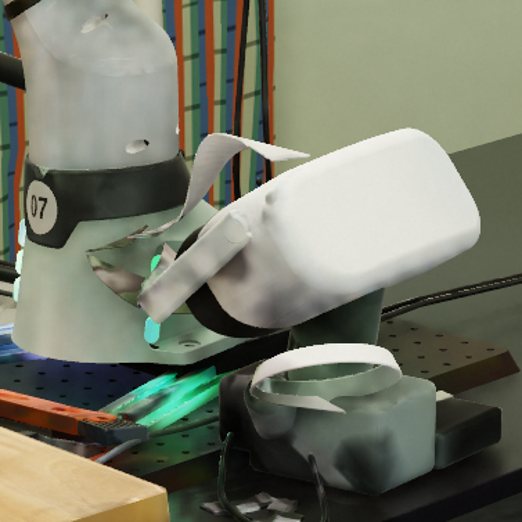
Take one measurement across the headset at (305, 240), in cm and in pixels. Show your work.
Actual span: about 24.0 cm
Edge pixels: (135, 307), (462, 179)
Span in the image = sqrt((462 - 135)^2 + (307 - 179)^2) = 351 px
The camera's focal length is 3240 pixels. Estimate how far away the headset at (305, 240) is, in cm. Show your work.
Depth = focal length * actual span / span in the image = 3240 * 24.0 / 351 = 221.5 cm
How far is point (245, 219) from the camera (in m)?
2.13
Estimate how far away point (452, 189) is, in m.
2.21
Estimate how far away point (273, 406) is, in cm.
218.9
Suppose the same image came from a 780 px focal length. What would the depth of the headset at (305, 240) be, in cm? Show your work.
Depth = focal length * actual span / span in the image = 780 * 24.0 / 351 = 53.3 cm
